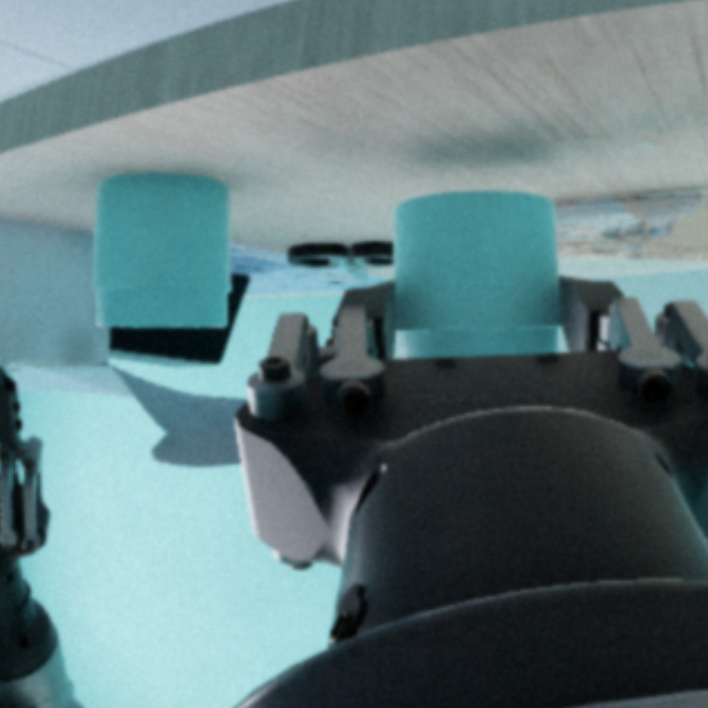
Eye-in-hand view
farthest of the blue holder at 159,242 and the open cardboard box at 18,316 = open cardboard box
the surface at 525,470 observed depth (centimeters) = 7.8
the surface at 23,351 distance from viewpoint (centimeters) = 33.1
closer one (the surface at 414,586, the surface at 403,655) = surface at 403,655
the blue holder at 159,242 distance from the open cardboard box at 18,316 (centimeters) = 13.4
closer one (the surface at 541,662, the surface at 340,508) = surface at 541,662
